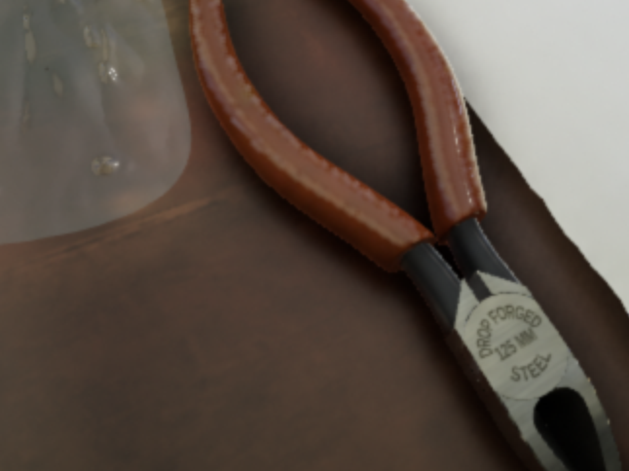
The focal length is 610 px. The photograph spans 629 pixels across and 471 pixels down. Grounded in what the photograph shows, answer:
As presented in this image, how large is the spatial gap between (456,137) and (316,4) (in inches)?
2.04

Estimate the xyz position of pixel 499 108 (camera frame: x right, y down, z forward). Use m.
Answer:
(0.039, -0.027, 0.124)

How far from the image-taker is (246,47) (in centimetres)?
13.4

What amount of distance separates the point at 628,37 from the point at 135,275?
118 millimetres

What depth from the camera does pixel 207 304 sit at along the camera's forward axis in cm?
11.4

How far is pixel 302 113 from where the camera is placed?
0.13 metres

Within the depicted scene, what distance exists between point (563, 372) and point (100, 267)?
0.268ft

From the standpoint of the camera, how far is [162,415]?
108mm

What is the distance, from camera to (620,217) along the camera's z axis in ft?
0.38

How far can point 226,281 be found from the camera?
0.378 feet

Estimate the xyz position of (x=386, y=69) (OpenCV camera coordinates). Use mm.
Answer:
(16, -38, 132)

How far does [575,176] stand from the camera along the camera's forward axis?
11.8 cm

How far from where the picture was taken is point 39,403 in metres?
0.11

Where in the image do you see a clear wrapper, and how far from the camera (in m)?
(6, 135), 0.123 m

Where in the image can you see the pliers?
[517, 388]

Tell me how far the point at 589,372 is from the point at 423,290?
3.3cm
